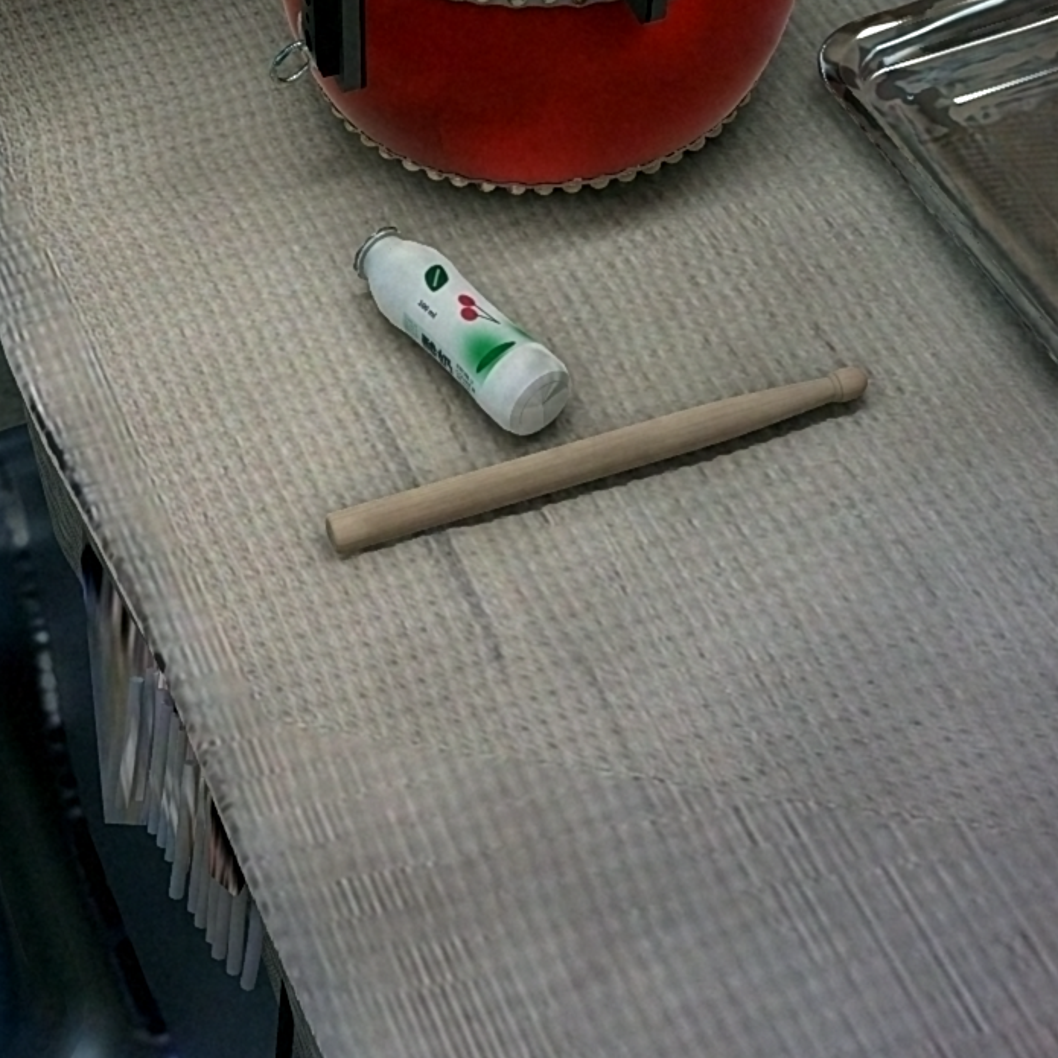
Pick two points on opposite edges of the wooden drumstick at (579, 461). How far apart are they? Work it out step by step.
Physical size ≈ 23.5 cm
Opposite edges: (328, 535), (867, 377)
Size in pixels = sqrt((867 - 328)^2 + (535 - 377)^2) = 562 px
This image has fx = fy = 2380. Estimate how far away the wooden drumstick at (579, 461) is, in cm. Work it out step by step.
Distance = focal length * physical size / size in pixels = 2380 * 23.5 / 562 = 99.5 cm
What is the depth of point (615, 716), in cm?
90.3
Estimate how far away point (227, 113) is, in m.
1.135
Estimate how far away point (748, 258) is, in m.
1.052
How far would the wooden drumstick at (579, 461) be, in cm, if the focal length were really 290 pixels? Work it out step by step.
Distance = focal length * physical size / size in pixels = 290 * 23.5 / 562 = 12.1 cm
